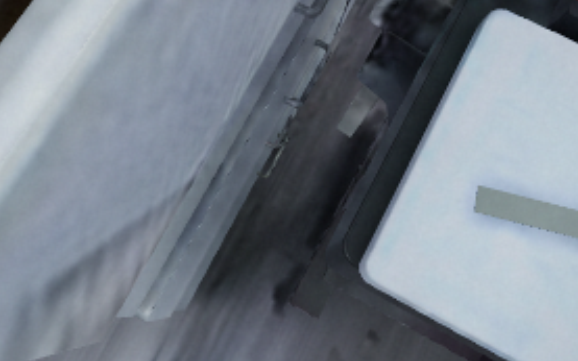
distance camera to the spot at pixel (x=211, y=182) (centimetres): 36.1
the spot at pixel (x=44, y=280) distance from viewpoint (centimetres): 9.5
proximity winner the spot at pixel (x=117, y=341) vs the spot at pixel (x=34, y=107): spot at pixel (x=34, y=107)
